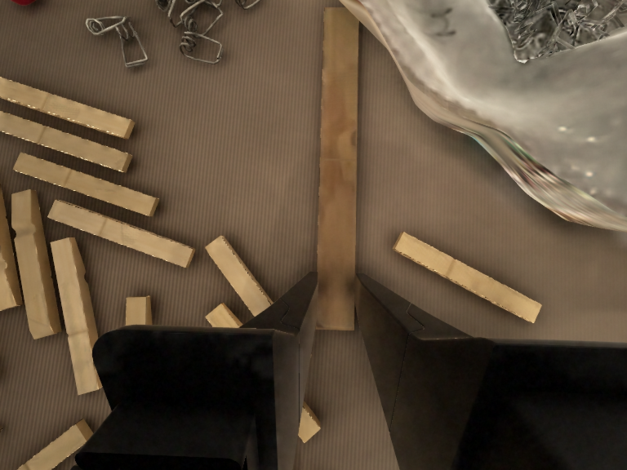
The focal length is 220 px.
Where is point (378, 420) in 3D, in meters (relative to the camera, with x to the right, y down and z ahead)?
(0.031, 0.090, 0.106)

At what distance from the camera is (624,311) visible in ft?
0.36

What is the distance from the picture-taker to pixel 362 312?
89 millimetres

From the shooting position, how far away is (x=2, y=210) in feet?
0.37

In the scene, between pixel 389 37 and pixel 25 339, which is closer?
pixel 389 37

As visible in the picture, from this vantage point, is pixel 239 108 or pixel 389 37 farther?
pixel 239 108

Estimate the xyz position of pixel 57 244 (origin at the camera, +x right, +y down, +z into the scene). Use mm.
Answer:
(-126, 5, 108)

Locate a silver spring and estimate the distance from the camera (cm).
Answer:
(221, 47), 11.8 cm

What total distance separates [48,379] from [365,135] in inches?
7.93

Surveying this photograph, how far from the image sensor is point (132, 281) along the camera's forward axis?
111mm

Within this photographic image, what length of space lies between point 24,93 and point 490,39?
0.24m

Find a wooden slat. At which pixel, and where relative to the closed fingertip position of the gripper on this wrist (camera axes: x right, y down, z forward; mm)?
[342,244], offset (5, -19, 1)

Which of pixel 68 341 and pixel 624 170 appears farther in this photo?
pixel 68 341

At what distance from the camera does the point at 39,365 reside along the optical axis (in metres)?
0.11

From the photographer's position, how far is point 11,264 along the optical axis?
11.0cm

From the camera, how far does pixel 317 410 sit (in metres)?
0.11

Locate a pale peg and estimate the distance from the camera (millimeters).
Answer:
(25, 221), 108 millimeters

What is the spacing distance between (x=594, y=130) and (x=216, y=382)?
0.14 m

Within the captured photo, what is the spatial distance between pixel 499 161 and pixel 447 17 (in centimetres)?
7.5

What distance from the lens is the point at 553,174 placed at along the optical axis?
8.5cm
